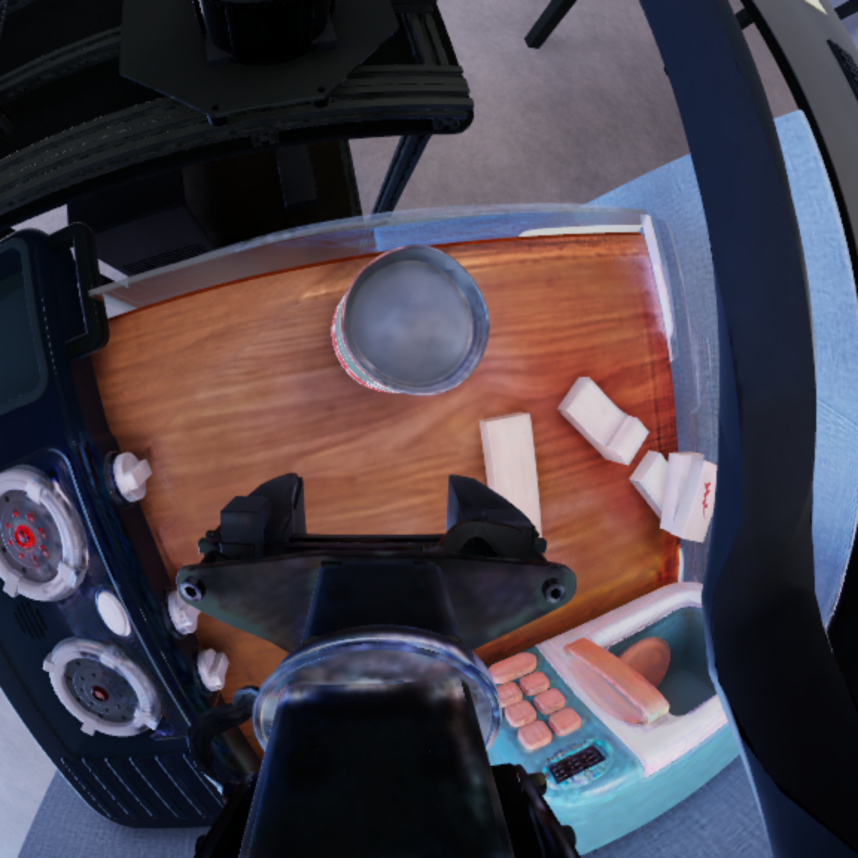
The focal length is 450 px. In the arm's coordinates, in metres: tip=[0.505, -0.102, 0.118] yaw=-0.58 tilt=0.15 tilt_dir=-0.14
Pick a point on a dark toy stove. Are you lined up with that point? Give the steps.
Dark toy stove: pixel (88, 612)
Going straight down, the gripper lands at: (350, 459)
Gap right in the picture ~ -0.170 m
Gap up in the picture ~ -0.090 m
Picture right, in the arm's axes = (cos(yaw), sin(yaw)) = (cos(-0.58), sin(-0.58)) = (0.836, -0.548)
Picture up, in the arm's axes = (-sin(yaw), cos(yaw)) = (0.548, 0.836)
Move = gap right * picture right + gap up * picture up = -0.170 * (0.836, -0.548) + (-0.090) * (0.548, 0.836) = (-0.191, 0.018) m
Goal = tip + move = (0.505, -0.102) + (-0.191, 0.018) = (0.314, -0.084) m
Length of the move = sqrt((-0.191)**2 + 0.018**2) = 0.192 m
Lined up (within 0.02 m)? 0.192 >= 0.02, so no
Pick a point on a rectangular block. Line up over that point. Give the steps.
Rectangular block: pixel (699, 477)
Going straight down, the gripper lands at: (350, 459)
Gap right in the picture ~ 0.253 m
Gap up in the picture ~ -0.017 m
Picture right, in the arm's axes = (cos(yaw), sin(yaw)) = (cos(-0.58), sin(-0.58)) = (0.836, -0.548)
Picture up, in the arm's axes = (-sin(yaw), cos(yaw)) = (0.548, 0.836)
Move = gap right * picture right + gap up * picture up = 0.253 * (0.836, -0.548) + (-0.017) * (0.548, 0.836) = (0.202, -0.153) m
Goal = tip + move = (0.505, -0.102) + (0.202, -0.153) = (0.707, -0.255) m
Length of the move = sqrt(0.202**2 + (-0.153)**2) = 0.253 m
Lined up already (within 0.02 m)? 0.253 >= 0.02, so no
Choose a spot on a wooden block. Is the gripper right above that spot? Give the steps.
Wooden block: pixel (586, 416)
Going straight down, the gripper lands at: (350, 459)
Gap right in the picture ~ 0.159 m
Gap up in the picture ~ 0.027 m
Picture right, in the arm's axes = (cos(yaw), sin(yaw)) = (cos(-0.58), sin(-0.58)) = (0.836, -0.548)
Picture up, in the arm's axes = (-sin(yaw), cos(yaw)) = (0.548, 0.836)
Move = gap right * picture right + gap up * picture up = 0.159 * (0.836, -0.548) + 0.027 * (0.548, 0.836) = (0.148, -0.065) m
Goal = tip + move = (0.505, -0.102) + (0.148, -0.065) = (0.653, -0.167) m
Length of the move = sqrt(0.148**2 + (-0.065)**2) = 0.162 m
Lined up (within 0.02 m)? 0.162 >= 0.02, so no
